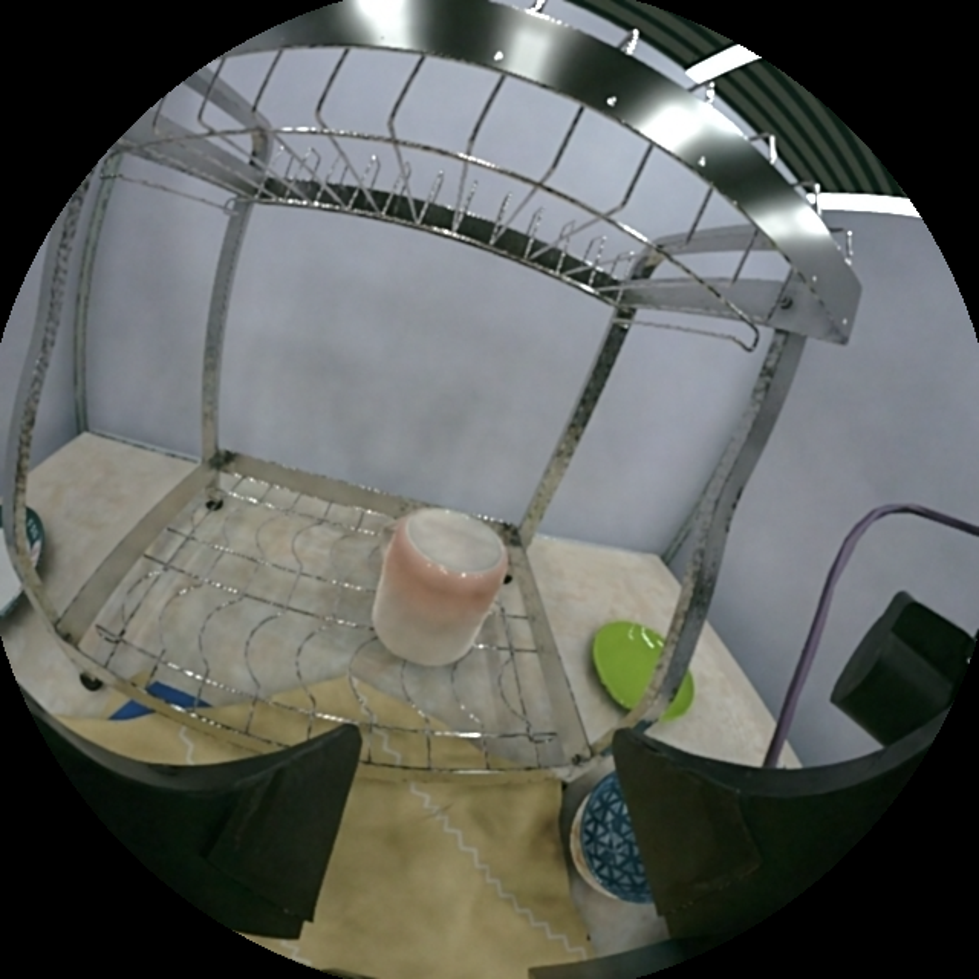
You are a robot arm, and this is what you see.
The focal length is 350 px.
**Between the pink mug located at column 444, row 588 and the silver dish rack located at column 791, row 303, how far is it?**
roughly 24.8cm

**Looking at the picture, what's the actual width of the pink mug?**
I'd estimate 8.0cm.

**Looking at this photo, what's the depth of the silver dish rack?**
11.0cm from the camera.

